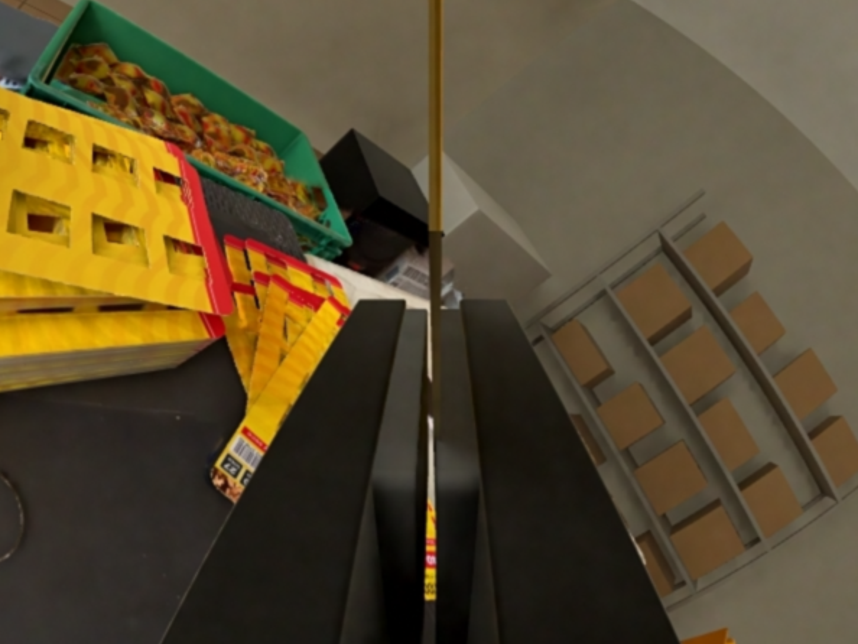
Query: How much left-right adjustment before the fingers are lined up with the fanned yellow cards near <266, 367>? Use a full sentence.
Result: The TCP must translate sideways to align with the fanned yellow cards near <266, 367>, by 6.0 in to the left.
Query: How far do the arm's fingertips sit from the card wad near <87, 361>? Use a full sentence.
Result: The distance separating the card wad near <87, 361> from the fingertips is 10.2 in.
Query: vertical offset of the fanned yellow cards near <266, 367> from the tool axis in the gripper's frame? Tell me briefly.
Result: Move 5.7 in down.
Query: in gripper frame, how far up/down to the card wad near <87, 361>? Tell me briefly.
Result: It's 2.6 in down in the gripper's frame.
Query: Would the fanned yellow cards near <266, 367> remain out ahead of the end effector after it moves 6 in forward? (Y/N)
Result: Y.
